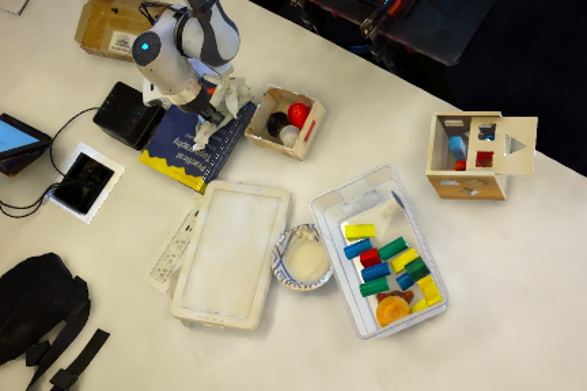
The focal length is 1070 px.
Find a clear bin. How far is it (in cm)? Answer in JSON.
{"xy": [329, 226], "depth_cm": 227.3}
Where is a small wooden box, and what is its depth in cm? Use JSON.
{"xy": [283, 98], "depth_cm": 248.1}
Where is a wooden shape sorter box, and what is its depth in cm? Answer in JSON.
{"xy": [440, 179], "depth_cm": 224.0}
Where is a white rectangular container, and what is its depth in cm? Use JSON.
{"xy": [246, 245], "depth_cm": 234.9}
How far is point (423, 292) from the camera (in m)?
2.199
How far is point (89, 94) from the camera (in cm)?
266.1
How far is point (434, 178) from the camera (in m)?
2.167
